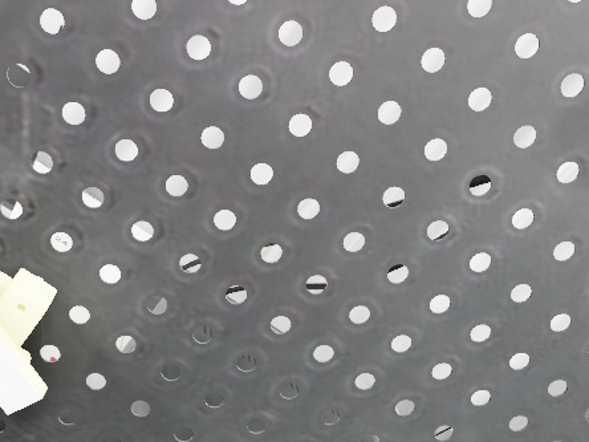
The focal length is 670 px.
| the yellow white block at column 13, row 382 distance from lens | 17.0 centimetres |
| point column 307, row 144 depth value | 17.3 centimetres |
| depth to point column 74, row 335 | 18.7 centimetres |
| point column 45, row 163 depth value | 65.3 centimetres |
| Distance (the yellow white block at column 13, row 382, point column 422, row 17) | 13.9 centimetres |
